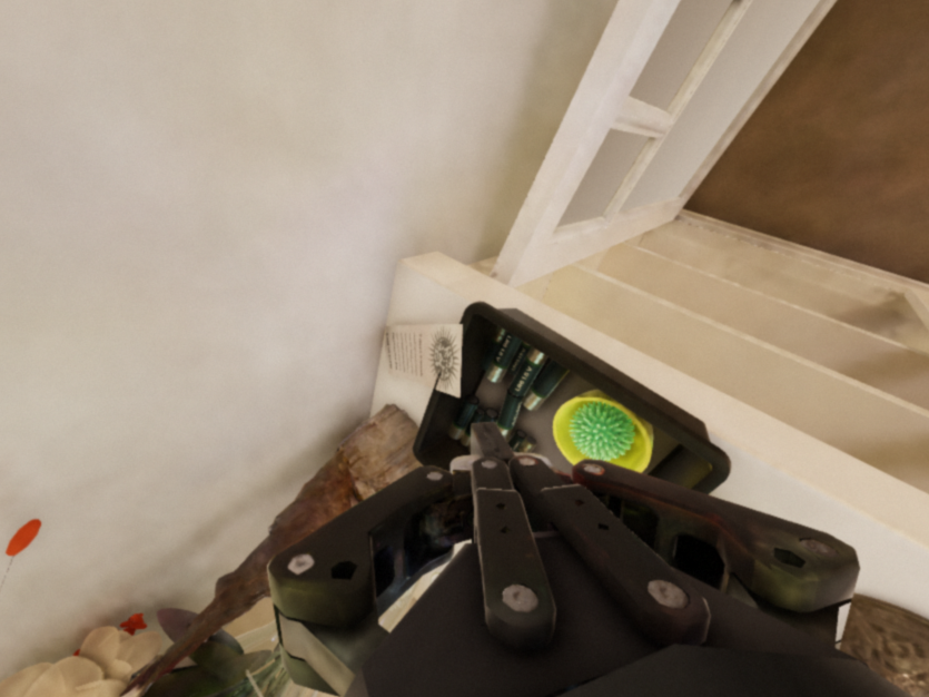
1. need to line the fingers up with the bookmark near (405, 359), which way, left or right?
For the bookmark, it's left.
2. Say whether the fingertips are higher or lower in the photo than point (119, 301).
In the photo, the fingertips appear lower than point (119, 301).
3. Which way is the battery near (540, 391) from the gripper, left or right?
Looks like right.
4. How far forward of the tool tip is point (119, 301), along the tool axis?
I'd say 53 millimeters.
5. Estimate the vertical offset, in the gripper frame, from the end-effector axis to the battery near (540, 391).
You'd move 12 millimeters down.
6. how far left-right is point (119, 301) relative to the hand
I'd say 188 millimeters to the left.
